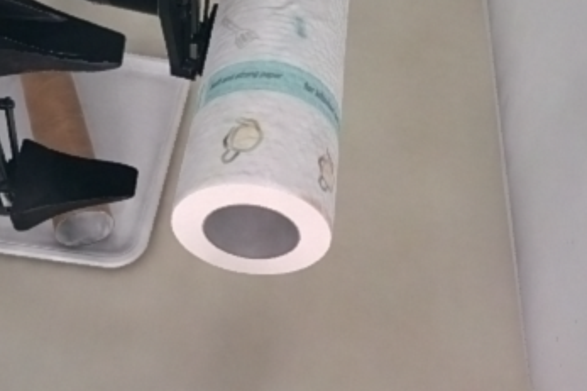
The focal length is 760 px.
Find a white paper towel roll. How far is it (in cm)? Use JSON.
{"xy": [257, 49], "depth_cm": 40.2}
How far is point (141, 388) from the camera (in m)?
0.609
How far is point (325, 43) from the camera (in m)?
0.425
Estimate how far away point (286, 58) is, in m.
0.400
